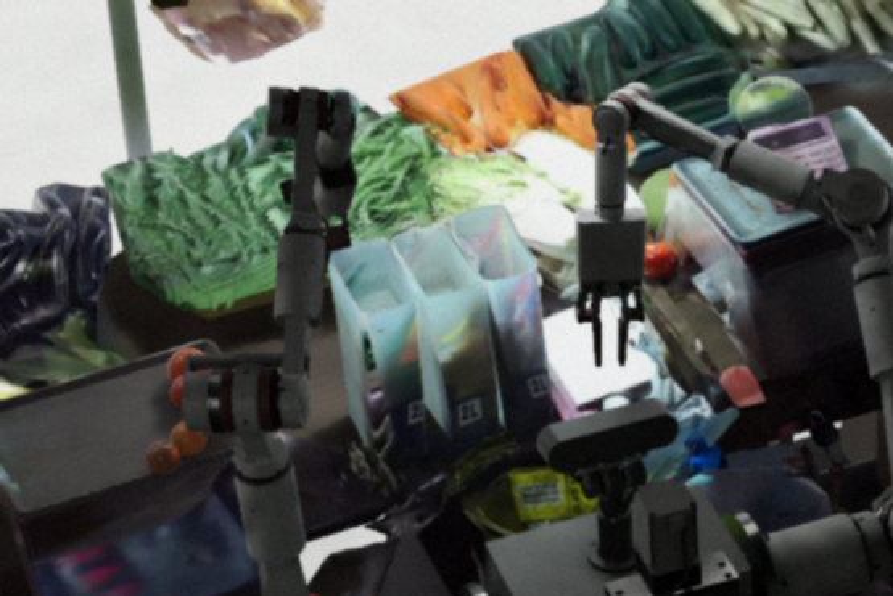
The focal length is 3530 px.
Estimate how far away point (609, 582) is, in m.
3.863
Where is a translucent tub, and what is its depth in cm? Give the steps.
Position in the image: (531, 401)
Edge pixels: (482, 206), (540, 425)
Apparent size = √((540 − 482)² + (425 − 206)²) = 227 px
Actual size ≈ 29.3 cm
Distance = focal length × actual size / apparent size = 3530 × 29.3 / 227 = 455.6 cm
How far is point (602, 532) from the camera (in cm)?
402.8
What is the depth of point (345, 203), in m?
4.130
